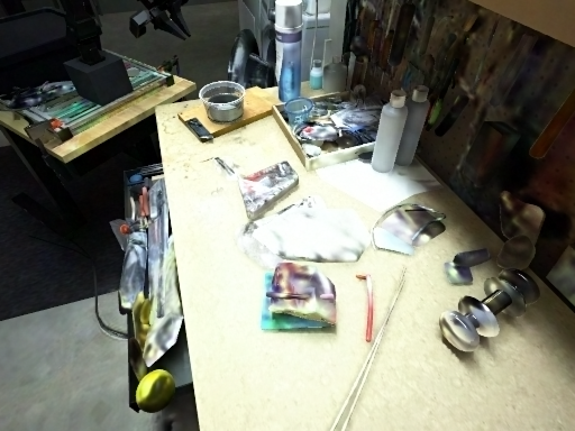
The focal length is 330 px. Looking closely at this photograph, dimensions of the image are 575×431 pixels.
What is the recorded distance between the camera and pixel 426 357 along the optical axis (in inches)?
19.09

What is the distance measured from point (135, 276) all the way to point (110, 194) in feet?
4.901

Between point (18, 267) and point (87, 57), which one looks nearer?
point (87, 57)

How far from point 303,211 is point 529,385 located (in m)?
0.424

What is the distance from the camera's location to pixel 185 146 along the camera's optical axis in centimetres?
83.5

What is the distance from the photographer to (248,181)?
2.342 feet

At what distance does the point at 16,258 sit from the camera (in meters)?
1.697

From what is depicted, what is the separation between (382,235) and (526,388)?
0.991 feet

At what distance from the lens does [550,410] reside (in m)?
0.437

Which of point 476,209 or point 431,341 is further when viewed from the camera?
point 476,209

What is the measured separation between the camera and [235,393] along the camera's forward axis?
45.4cm

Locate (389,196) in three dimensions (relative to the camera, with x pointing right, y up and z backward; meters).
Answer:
(0.217, 0.040, -0.710)

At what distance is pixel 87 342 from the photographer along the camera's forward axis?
1.418m

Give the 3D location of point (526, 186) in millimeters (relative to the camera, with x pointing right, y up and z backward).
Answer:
(410, 49, -571)

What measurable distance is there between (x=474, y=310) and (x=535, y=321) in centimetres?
13.9

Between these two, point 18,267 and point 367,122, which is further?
point 18,267

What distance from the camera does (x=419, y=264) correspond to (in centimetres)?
59.4
